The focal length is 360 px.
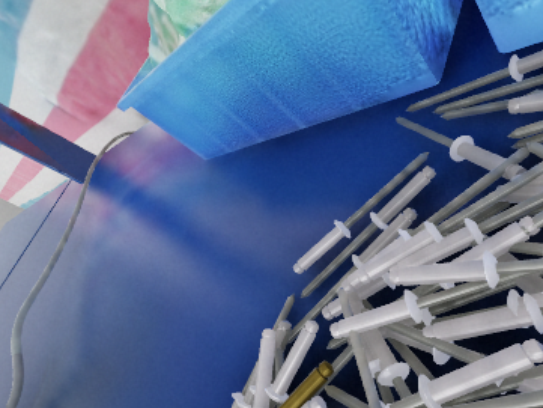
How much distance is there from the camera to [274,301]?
10.4 cm

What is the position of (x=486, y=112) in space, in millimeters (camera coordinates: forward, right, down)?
(83, 51, -21)

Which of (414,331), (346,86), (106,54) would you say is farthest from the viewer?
(106,54)

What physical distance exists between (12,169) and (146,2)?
129.5 centimetres

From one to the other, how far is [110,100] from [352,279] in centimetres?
53.3

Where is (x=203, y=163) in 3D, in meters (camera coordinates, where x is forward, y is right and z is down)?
(0.210, -0.038, -0.023)

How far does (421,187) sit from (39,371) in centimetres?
25.1

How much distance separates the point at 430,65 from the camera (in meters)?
0.099

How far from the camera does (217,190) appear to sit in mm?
176

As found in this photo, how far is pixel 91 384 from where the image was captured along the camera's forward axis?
6.43 inches

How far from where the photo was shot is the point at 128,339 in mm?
160

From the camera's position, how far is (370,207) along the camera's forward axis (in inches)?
3.66

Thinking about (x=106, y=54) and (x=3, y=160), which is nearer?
(x=106, y=54)

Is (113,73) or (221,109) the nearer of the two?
(221,109)

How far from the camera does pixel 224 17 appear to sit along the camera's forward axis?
0.107 metres

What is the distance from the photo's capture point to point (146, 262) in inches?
7.59

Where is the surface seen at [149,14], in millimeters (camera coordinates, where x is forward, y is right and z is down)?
(176, -56, -87)

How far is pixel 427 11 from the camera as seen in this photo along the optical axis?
9.9 cm

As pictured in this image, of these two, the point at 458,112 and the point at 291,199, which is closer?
the point at 458,112

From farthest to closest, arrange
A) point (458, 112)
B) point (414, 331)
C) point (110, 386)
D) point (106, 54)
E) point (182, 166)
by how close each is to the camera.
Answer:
point (106, 54) → point (182, 166) → point (110, 386) → point (458, 112) → point (414, 331)

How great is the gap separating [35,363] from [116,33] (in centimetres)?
32.9

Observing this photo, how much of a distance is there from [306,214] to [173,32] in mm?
110

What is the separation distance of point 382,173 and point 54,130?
85.2cm
